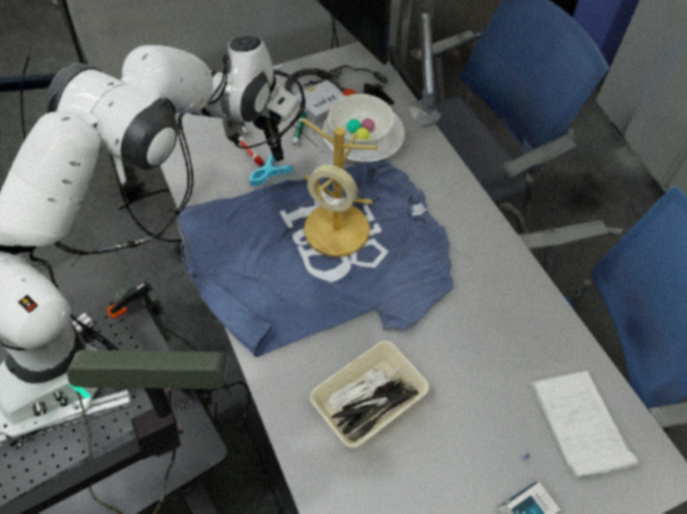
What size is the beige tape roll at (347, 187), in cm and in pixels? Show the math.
Physical span ≈ 11.3 cm
Edge pixels: (314, 170), (350, 205)
Span in the image = √((350 - 314)² + (205 - 170)²) = 50 px
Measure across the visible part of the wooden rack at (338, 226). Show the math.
Physical span ≈ 16.4 cm
Edge pixels: (304, 231), (369, 231)
Span in the image = 369 - 304 = 65 px
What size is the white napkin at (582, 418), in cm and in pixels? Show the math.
Physical span ≈ 21.5 cm
Edge pixels: (562, 374), (607, 472)
Span in the image = √((607 - 562)² + (472 - 374)²) = 108 px
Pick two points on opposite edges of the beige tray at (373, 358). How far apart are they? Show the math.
Physical span ≈ 22.0 cm
Edge pixels: (328, 423), (409, 360)
Span in the image = √((409 - 328)² + (423 - 360)²) = 103 px
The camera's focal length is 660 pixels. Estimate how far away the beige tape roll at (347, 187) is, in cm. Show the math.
Distance from the camera = focal length · physical span / span in the image = 660 · 11.3 / 50 = 149.2 cm
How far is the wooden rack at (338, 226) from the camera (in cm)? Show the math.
Distance from the camera = focal length · physical span / span in the image = 660 · 16.4 / 65 = 166.5 cm
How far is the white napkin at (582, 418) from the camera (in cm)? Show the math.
Distance from the camera = focal length · physical span / span in the image = 660 · 21.5 / 108 = 131.4 cm
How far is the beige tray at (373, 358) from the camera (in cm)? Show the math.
Distance from the camera = focal length · physical span / span in the image = 660 · 22.0 / 103 = 141.0 cm
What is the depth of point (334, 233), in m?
1.643
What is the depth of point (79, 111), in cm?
101.7
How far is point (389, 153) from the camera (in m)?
1.784
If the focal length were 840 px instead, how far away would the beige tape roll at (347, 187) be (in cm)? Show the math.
Distance from the camera = focal length · physical span / span in the image = 840 · 11.3 / 50 = 189.8 cm
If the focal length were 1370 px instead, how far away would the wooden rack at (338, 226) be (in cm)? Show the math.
Distance from the camera = focal length · physical span / span in the image = 1370 · 16.4 / 65 = 345.7 cm
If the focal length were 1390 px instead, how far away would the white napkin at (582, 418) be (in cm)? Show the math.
Distance from the camera = focal length · physical span / span in the image = 1390 · 21.5 / 108 = 276.7 cm
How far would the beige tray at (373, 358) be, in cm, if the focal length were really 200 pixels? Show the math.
Distance from the camera = focal length · physical span / span in the image = 200 · 22.0 / 103 = 42.7 cm
